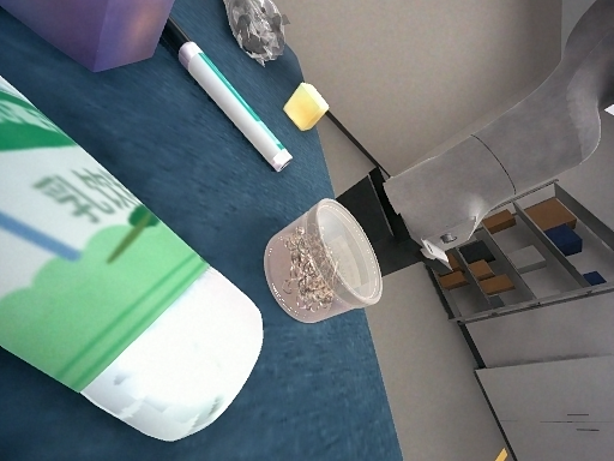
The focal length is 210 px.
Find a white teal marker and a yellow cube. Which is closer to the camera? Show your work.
White teal marker: pixel (210, 78), depth ≈ 14.6 cm
Yellow cube: pixel (299, 103), depth ≈ 24.1 cm
Compare the depths: 14.6 < 24.1
Answer: white teal marker
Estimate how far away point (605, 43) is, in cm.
23.6
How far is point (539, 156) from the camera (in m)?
0.261
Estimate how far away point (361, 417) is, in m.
0.112
